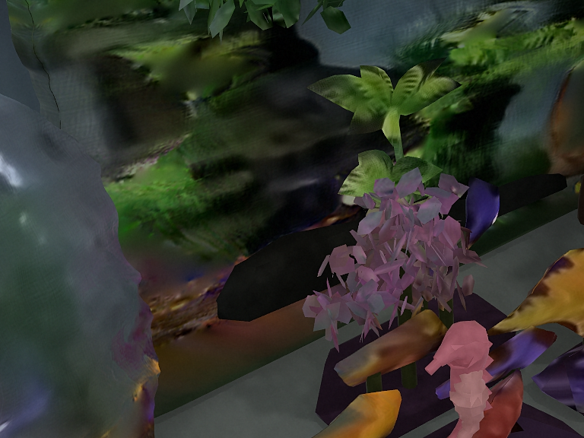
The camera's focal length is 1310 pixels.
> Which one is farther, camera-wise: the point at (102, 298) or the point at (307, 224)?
The point at (307, 224)
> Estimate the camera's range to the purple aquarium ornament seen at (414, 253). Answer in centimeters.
Around 42.4 cm
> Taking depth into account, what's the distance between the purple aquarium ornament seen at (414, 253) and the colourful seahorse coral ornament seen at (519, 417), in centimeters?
Around 7.4 cm
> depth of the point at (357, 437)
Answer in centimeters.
Around 41.5 cm
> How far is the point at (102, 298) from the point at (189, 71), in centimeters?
Around 9.4 cm
